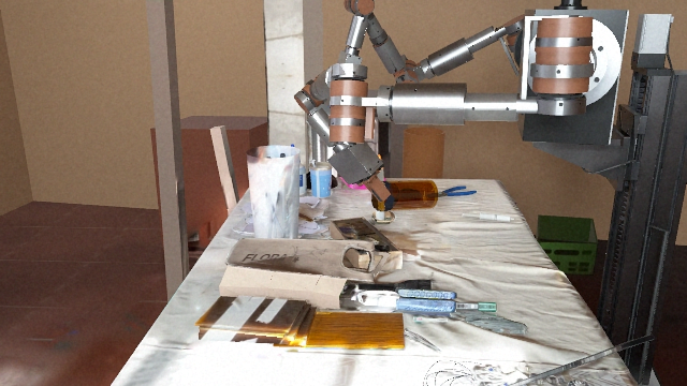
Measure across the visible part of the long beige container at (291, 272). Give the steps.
Actual size ≈ 28.5 cm
Edge pixels: (225, 272), (376, 274)
Apparent size = √((376 − 225)² + (274 − 272)²) = 151 px
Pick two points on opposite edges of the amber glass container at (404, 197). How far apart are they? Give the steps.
Actual size ≈ 7.3 cm
Edge pixels: (403, 180), (405, 209)
Apparent size = √((405 − 403)² + (209 − 180)²) = 29 px
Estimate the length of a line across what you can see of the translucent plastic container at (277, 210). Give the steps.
Actual size ≈ 10.4 cm
Edge pixels: (250, 192), (299, 192)
Apparent size = 299 − 250 = 49 px
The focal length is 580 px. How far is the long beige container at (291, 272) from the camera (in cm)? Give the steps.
Depth = focal length × actual size / apparent size = 580 × 28.5 / 151 = 109.5 cm
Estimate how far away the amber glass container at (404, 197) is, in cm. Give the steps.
Depth = focal length × actual size / apparent size = 580 × 7.3 / 29 = 146.0 cm
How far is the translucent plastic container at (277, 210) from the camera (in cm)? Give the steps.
Depth = focal length × actual size / apparent size = 580 × 10.4 / 49 = 123.1 cm
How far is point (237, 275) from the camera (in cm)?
109.4
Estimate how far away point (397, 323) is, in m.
1.038
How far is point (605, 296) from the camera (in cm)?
154.3
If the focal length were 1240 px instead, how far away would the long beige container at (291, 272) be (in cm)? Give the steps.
Depth = focal length × actual size / apparent size = 1240 × 28.5 / 151 = 234.0 cm
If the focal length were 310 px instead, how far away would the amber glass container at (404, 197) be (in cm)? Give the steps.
Depth = focal length × actual size / apparent size = 310 × 7.3 / 29 = 78.0 cm
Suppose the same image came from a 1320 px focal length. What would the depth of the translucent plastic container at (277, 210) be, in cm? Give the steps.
Depth = focal length × actual size / apparent size = 1320 × 10.4 / 49 = 280.2 cm
